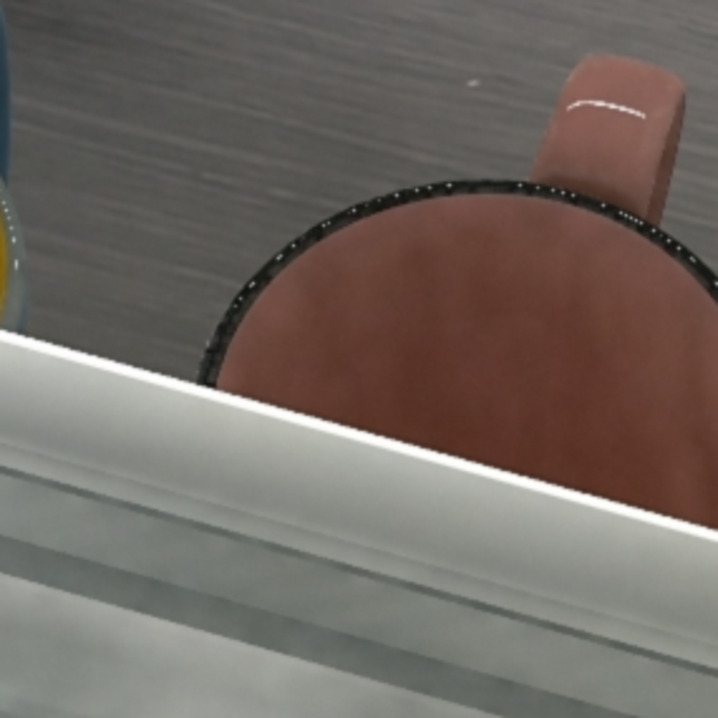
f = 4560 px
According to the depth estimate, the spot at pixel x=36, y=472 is 32.1 centimeters from the camera.
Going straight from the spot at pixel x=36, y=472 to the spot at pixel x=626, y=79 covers 39.5 centimeters.
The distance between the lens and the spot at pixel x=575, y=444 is 73.8 centimeters.
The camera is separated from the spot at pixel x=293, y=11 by 85.5 centimeters.
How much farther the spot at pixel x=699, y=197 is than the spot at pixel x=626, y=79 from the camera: 12.5 centimeters.
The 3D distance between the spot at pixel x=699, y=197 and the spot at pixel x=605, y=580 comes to 52.0 centimeters.
